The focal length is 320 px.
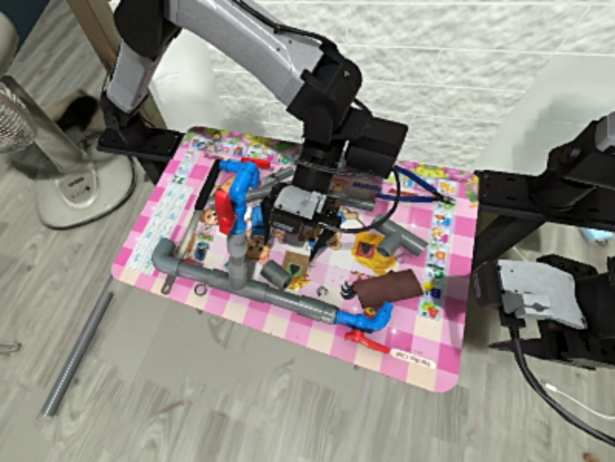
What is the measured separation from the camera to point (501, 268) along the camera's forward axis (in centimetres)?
35.4

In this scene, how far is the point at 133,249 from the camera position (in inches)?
21.95

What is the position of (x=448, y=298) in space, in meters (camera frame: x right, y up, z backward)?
(0.202, -0.106, -0.546)

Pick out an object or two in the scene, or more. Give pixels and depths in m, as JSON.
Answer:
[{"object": "hacksaw blade", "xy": [193, 221], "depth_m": 0.588}, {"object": "brown sandpaper", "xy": [407, 285], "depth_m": 0.544}, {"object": "gray pipe", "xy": [65, 373], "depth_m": 0.668}]

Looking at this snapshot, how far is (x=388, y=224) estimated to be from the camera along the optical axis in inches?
22.57

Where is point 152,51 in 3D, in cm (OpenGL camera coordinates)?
(-20.5, 23.2, -38.7)

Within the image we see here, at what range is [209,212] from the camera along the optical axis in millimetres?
604

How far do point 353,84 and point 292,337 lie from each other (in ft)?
1.18

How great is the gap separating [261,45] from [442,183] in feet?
1.40

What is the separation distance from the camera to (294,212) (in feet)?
1.36

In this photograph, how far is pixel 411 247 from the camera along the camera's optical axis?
56.2 cm

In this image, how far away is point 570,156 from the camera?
1.716 ft

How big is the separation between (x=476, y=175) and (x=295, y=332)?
43.5cm

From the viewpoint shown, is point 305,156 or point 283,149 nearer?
point 305,156

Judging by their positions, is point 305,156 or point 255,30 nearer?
point 255,30

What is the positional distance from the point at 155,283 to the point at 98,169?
67.2 cm

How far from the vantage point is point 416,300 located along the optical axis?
21.33 inches

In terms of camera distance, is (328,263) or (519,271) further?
(328,263)
